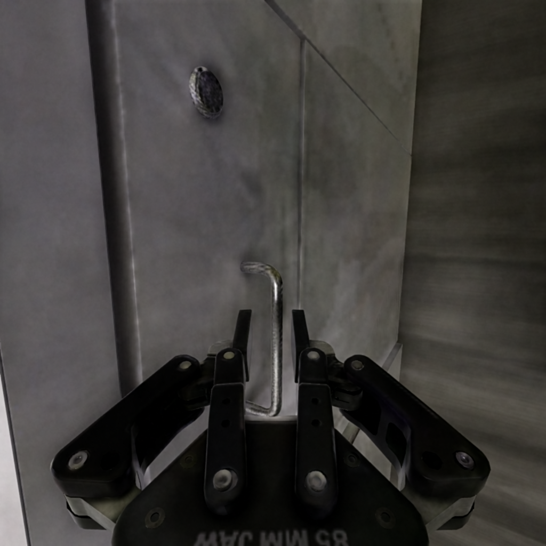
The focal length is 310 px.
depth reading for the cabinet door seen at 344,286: 39 centimeters
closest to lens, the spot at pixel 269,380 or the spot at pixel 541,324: the spot at pixel 269,380
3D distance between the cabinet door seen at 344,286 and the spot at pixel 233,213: 23 centimeters
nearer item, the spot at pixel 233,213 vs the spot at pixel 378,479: the spot at pixel 378,479
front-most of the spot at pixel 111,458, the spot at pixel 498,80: the spot at pixel 111,458
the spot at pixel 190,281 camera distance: 17 centimeters
